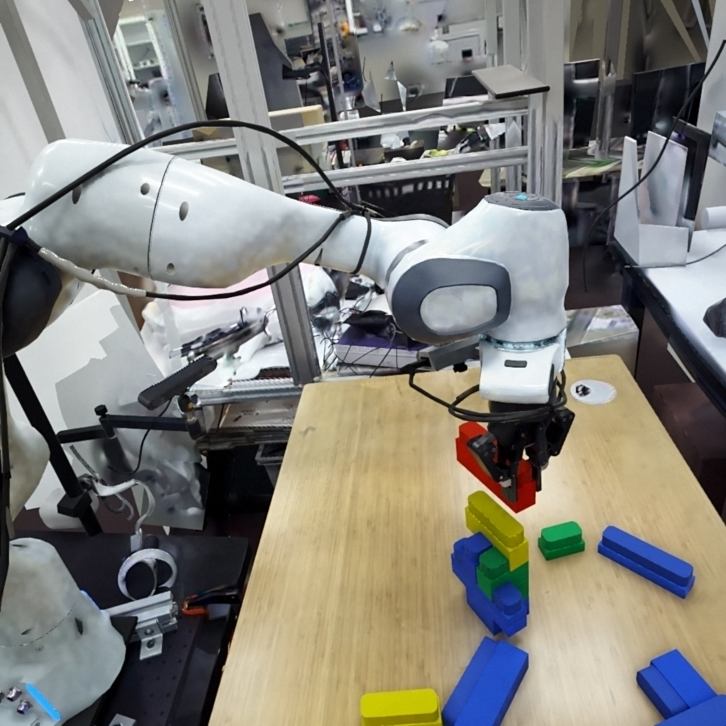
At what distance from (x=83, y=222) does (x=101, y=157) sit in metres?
0.054

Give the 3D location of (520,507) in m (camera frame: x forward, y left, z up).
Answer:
(0.690, -0.192, -0.177)

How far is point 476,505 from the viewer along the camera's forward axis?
766 millimetres

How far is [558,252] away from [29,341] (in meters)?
0.466

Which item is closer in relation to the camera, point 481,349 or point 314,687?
point 481,349

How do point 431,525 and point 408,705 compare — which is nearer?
point 408,705

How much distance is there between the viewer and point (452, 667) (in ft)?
2.481

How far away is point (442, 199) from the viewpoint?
87.22 inches

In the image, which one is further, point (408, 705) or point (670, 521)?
point (670, 521)

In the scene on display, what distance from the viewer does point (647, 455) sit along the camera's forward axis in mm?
1032

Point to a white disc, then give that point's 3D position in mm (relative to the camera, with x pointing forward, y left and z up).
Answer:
(595,395), at (1201, -495, -70)

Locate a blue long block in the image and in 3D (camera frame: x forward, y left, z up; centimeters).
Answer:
[500, 679], at (70.2, -17.1, -39.3)

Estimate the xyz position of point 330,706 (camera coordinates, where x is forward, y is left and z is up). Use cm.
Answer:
(73.8, 4.2, -44.8)

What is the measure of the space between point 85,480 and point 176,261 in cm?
83.9

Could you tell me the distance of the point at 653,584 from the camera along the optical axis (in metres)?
0.813

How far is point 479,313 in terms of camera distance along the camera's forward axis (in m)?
0.516

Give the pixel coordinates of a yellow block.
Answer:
(478, 506)

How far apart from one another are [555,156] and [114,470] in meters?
1.163

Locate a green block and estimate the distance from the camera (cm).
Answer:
[487,581], 73.5 cm

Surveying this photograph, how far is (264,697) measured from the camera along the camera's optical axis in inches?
30.00

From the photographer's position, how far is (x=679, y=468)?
993mm
